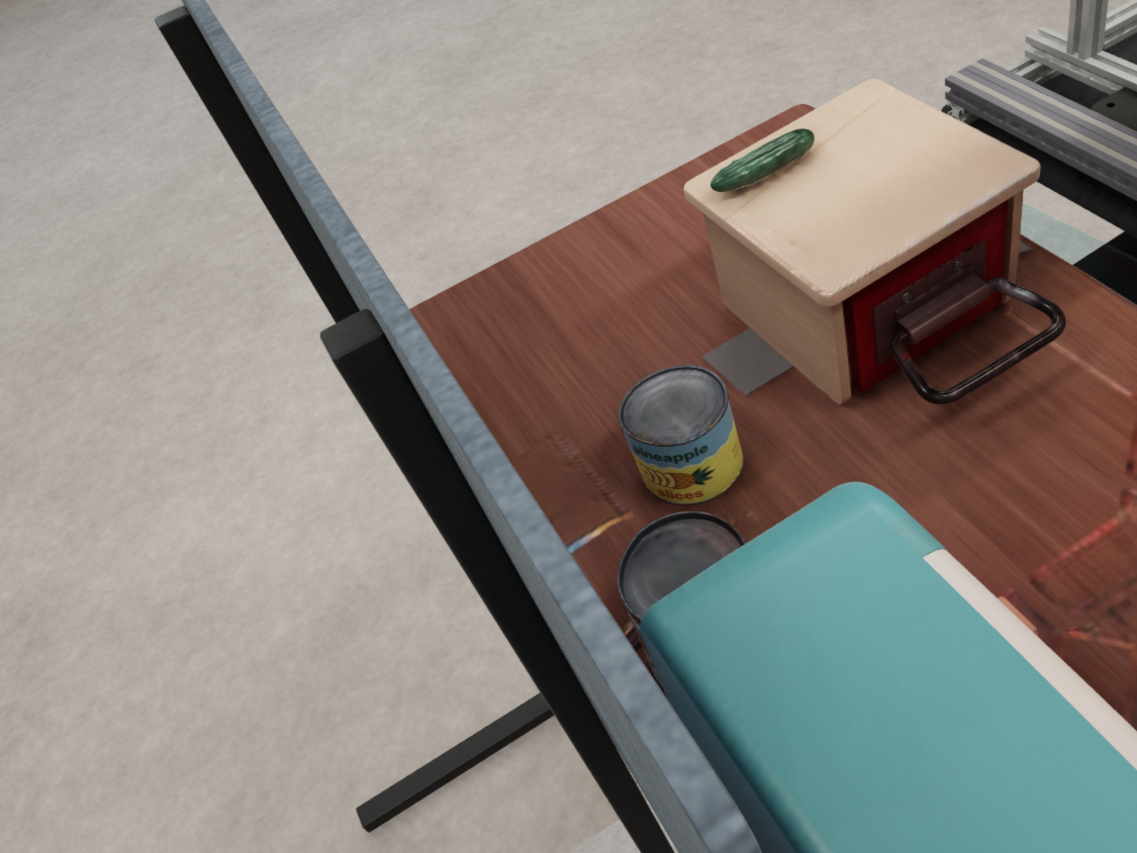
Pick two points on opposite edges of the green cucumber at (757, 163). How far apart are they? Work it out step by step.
True span ≈ 7.4 cm
Endpoints: (711, 187), (814, 136)
Apparent span = sqrt((814 - 711)^2 + (187 - 136)^2) = 115 px
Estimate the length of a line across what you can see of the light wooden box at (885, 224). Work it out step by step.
True span ≈ 20.5 cm
Endpoints: (731, 311), (1017, 150)
Apparent span = sqrt((1017 - 731)^2 + (311 - 150)^2) = 328 px
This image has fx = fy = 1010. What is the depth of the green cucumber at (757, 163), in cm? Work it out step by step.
Distance = focal length * true span / apparent span = 1010 * 7.4 / 115 = 65.0 cm
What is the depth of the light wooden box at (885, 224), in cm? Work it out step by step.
Distance = focal length * true span / apparent span = 1010 * 20.5 / 328 = 63.1 cm
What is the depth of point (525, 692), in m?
1.33
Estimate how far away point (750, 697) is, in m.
0.35
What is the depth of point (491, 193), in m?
2.15
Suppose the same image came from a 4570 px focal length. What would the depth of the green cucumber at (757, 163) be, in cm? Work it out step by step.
Distance = focal length * true span / apparent span = 4570 * 7.4 / 115 = 294.1 cm
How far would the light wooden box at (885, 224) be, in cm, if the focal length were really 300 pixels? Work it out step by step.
Distance = focal length * true span / apparent span = 300 * 20.5 / 328 = 18.8 cm
